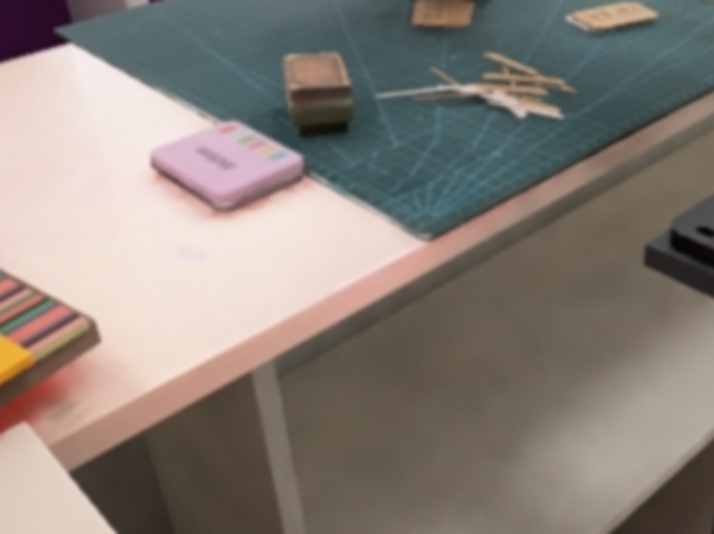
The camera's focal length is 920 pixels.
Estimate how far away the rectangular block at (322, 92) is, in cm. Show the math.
Real size ~ 3.8 cm
Opposite edges: (286, 97), (351, 89)
Apparent size = sqrt((351 - 286)**2 + (97 - 89)**2) = 65 px
Distance from the camera = focal length * real size / apparent size = 920 * 3.8 / 65 = 53.8 cm
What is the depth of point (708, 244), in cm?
41.6
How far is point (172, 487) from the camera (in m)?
0.89
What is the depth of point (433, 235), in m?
0.46
